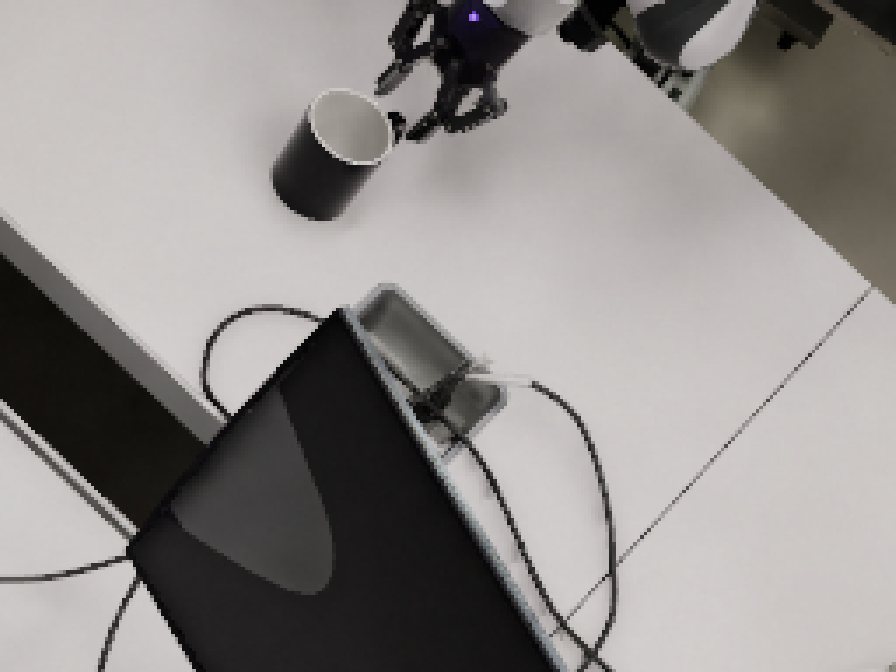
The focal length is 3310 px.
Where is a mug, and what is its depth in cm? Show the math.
Position in the image: (327, 190)
Opposite edges: (294, 212), (370, 98)
Size in pixels = sqrt((370 - 294)^2 + (212 - 98)^2) = 137 px
True size: about 12.5 cm
Distance from the camera = focal length * true size / size in pixels = 3310 * 12.5 / 137 = 302.0 cm
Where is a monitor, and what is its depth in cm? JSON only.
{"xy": [362, 565], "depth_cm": 240.2}
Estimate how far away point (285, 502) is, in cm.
244.7
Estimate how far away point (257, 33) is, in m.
3.123
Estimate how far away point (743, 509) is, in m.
3.085
